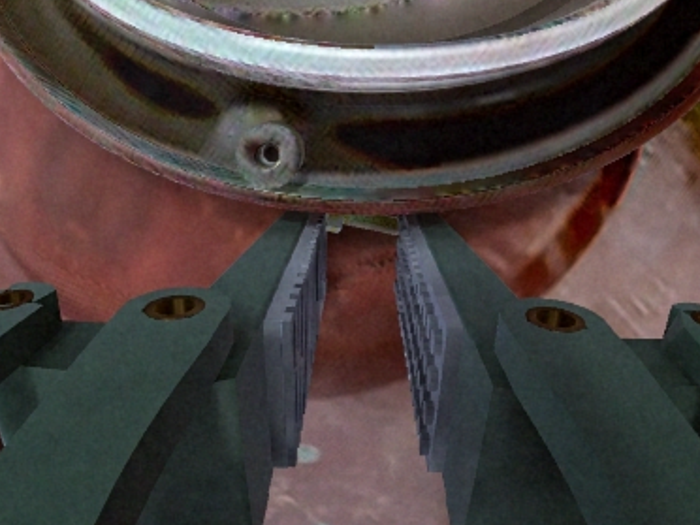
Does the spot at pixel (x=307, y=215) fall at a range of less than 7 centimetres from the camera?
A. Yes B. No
B
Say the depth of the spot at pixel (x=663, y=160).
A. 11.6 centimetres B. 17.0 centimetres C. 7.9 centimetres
A
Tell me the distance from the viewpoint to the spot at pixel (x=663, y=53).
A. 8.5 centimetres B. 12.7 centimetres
A
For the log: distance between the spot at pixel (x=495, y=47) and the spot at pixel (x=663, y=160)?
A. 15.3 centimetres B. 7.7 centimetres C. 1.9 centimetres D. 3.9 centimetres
B
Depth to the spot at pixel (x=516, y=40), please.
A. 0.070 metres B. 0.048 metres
A
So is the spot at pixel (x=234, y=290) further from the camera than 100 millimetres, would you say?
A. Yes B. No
B
